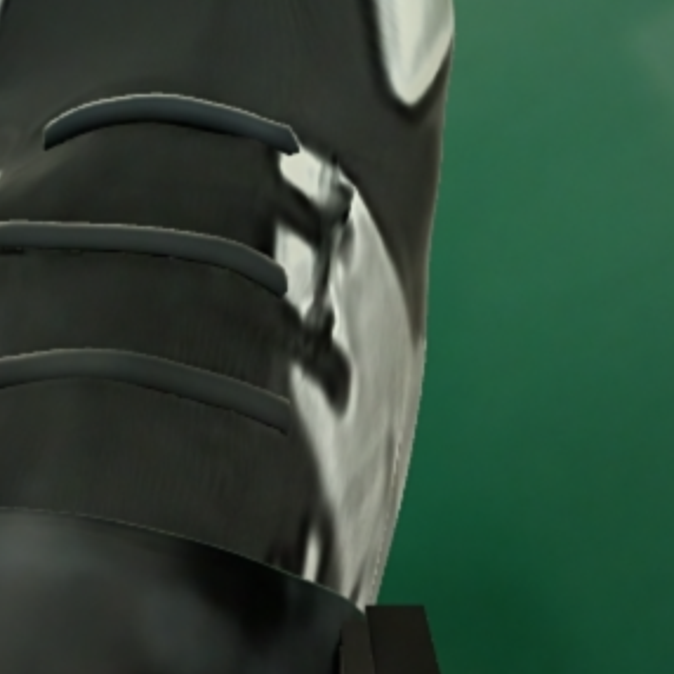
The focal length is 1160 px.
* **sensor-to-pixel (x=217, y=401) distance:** 12.4 cm
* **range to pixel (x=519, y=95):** 39.9 cm
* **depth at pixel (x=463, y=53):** 40.2 cm
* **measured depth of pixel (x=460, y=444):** 39.3 cm
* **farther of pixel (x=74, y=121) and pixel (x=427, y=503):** pixel (x=427, y=503)
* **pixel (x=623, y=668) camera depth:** 38.3 cm
